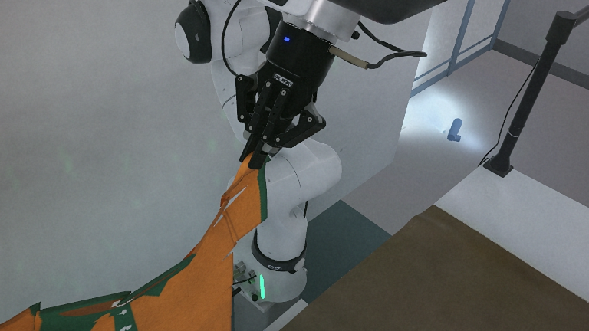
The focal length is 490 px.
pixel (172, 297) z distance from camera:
618 millimetres.
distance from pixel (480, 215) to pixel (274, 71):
922 millimetres.
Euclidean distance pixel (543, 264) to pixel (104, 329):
1038 millimetres.
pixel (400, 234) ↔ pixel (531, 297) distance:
320 millimetres.
